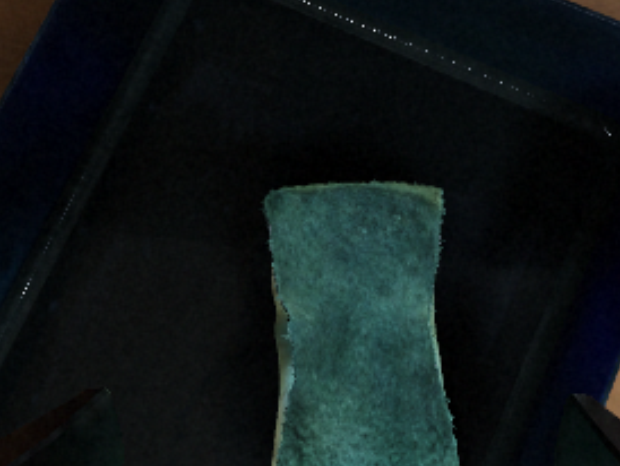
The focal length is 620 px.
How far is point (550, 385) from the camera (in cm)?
19.1
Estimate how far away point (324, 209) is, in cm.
17.9
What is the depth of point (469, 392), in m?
0.202
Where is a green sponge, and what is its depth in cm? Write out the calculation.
Position in the image: (351, 338)
Edge pixels: (278, 351), (438, 347)
Apparent span = √((438 − 278)² + (351 − 347)²) = 160 px
Physical span ≈ 4.9 cm
Distance from the camera = focal length × physical span / apparent span = 620 × 4.9 / 160 = 19.0 cm
